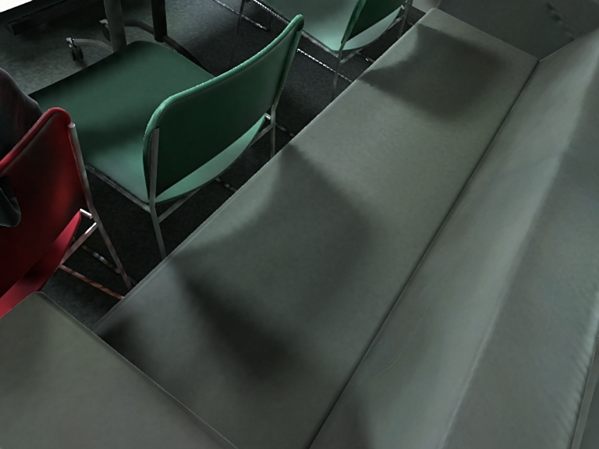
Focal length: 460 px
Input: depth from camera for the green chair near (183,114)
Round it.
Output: 0.84 m
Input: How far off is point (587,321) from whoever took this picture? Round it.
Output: 0.79 m
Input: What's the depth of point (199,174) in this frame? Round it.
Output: 1.12 m
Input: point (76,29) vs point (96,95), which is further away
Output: Point (76,29)
